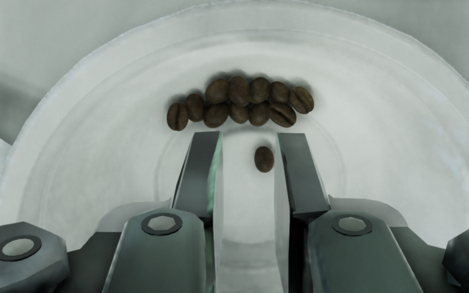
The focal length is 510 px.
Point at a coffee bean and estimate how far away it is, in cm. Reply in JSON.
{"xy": [261, 164], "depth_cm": 19.0}
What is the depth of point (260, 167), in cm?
19.0
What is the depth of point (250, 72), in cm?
18.0
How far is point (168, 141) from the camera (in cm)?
19.1
